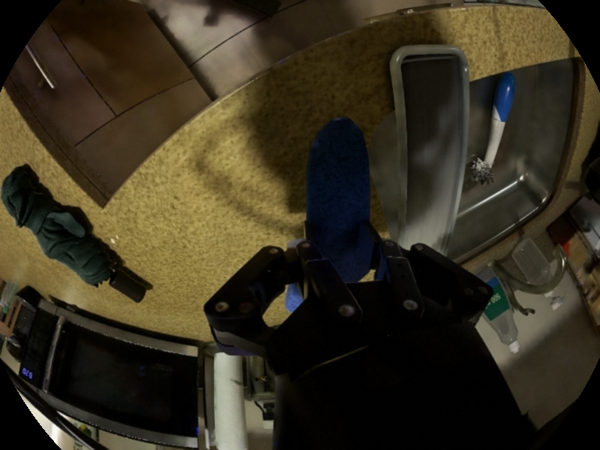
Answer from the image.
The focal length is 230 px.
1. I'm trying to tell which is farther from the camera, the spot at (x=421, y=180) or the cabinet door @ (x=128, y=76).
cabinet door @ (x=128, y=76)
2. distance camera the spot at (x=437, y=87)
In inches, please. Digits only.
6.2
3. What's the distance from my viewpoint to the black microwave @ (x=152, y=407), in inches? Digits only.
12.2
